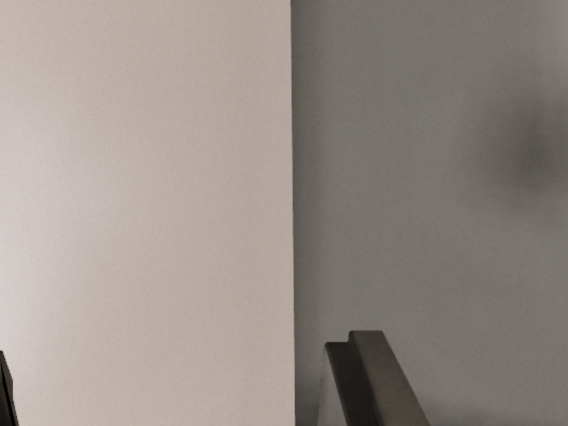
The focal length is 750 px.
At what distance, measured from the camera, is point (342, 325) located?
7.19 inches

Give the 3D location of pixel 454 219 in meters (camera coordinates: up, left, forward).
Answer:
(-0.002, -0.036, 0.164)

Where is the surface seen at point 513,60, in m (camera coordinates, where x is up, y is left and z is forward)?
(0.030, -0.045, 0.156)

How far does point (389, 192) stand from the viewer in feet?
0.570

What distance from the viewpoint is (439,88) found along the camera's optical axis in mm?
166

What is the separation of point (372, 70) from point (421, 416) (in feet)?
0.379

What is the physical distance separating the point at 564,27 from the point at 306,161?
0.211ft

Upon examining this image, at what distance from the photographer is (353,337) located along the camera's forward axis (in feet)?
0.280

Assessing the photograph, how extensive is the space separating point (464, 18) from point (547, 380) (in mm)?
75

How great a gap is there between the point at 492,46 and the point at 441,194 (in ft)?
0.103

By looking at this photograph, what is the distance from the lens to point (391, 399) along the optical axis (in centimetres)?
7.5

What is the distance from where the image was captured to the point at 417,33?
6.64 inches

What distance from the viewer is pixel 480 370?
0.531 feet

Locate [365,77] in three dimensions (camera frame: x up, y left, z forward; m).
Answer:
(0.031, -0.018, 0.177)

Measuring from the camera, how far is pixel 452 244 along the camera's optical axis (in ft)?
0.541

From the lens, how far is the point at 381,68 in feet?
0.572
